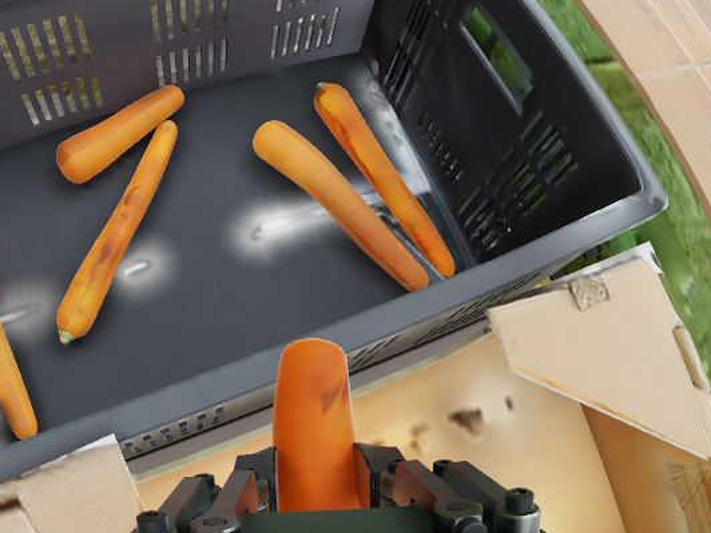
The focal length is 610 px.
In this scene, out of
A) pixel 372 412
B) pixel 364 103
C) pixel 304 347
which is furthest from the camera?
pixel 364 103

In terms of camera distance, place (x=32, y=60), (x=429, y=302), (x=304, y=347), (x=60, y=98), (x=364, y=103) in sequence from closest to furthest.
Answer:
(x=304, y=347) < (x=429, y=302) < (x=32, y=60) < (x=60, y=98) < (x=364, y=103)

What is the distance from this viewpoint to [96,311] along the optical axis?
0.490 m

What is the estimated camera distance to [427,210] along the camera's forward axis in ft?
2.086

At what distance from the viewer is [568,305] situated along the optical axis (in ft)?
1.169

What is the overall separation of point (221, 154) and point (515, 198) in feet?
0.955

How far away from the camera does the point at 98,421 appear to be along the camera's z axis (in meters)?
0.271

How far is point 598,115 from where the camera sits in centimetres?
40.8

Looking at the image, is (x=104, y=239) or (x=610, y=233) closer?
(x=610, y=233)

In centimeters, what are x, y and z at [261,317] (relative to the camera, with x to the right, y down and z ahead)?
(-8.6, 4.6, 55.0)

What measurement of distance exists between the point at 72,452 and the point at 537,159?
406 mm

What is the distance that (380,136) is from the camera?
2.150 feet

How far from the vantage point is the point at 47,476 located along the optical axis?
247 mm

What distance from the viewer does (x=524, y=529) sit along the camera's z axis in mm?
114

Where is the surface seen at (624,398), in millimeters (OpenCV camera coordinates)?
(169, 76, 345)

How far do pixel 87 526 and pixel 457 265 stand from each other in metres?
0.458

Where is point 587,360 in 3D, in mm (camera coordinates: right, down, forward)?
(141, 53, 347)

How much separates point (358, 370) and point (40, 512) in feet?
1.142

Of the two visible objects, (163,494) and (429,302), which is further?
(163,494)

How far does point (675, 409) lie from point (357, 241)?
1.070ft

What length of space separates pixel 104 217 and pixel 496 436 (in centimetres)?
40.5

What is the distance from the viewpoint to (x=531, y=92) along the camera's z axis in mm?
463

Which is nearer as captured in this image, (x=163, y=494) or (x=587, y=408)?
(x=163, y=494)
